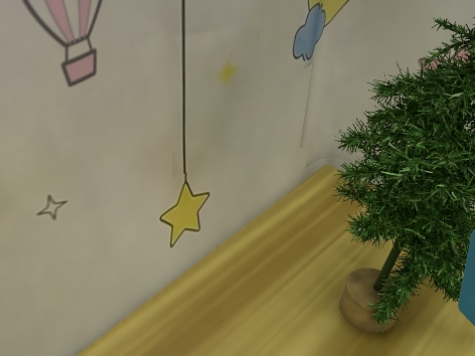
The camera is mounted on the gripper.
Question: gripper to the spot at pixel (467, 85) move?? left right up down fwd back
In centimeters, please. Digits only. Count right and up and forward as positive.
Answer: [+21.9, +1.9, +35.7]

